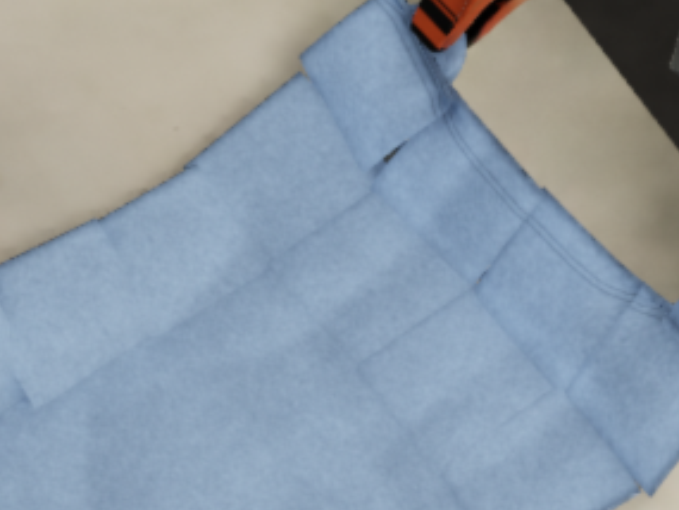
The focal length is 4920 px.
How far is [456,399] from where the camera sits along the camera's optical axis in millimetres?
2455

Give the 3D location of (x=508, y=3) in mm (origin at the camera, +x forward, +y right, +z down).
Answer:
(2495, 86, -127)

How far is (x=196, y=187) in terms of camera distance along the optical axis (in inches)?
99.70

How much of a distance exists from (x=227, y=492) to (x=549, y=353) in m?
0.17

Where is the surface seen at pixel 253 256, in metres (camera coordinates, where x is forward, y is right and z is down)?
(2.519, -0.044, 0.001)

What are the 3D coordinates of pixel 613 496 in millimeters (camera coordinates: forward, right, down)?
(2407, 134, 118)

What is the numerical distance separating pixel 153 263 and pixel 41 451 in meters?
0.12

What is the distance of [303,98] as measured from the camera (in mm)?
2546

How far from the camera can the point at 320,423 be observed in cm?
245.7

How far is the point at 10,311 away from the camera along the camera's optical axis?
248.1cm

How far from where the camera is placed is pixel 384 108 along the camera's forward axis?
252.1 cm

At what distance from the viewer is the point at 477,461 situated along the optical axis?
2435mm

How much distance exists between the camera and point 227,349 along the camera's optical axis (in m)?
2.49

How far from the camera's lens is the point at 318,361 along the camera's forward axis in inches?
97.63

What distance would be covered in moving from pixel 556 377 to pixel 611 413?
0.127 feet

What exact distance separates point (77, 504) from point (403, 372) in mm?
178

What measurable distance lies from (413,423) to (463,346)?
0.159ft
